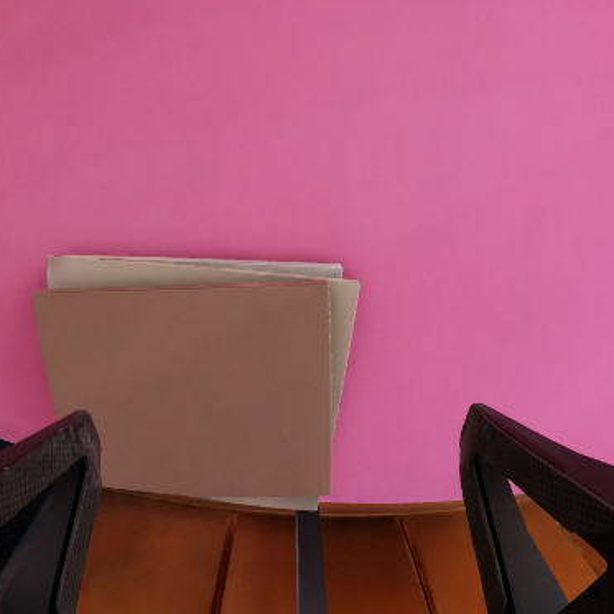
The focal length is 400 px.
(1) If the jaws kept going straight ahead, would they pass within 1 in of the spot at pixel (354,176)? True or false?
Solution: False.
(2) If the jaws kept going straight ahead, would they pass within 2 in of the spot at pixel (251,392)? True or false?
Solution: False.
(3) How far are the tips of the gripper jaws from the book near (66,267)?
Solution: I estimate 27.2 cm.
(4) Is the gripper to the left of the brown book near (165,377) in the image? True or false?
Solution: False.
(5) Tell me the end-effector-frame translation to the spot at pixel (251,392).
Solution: In the tool frame, the offset from the fingertips to the spot at pixel (251,392) is 1.9 cm to the left, 12.2 cm down and 16.4 cm forward.
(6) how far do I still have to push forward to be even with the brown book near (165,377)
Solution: About 16.8 cm.
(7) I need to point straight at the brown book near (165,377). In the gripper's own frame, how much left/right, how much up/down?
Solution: The gripper should go 8.4 cm to the left and 11.4 cm down.
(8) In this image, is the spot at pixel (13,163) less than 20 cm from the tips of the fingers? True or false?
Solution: False.
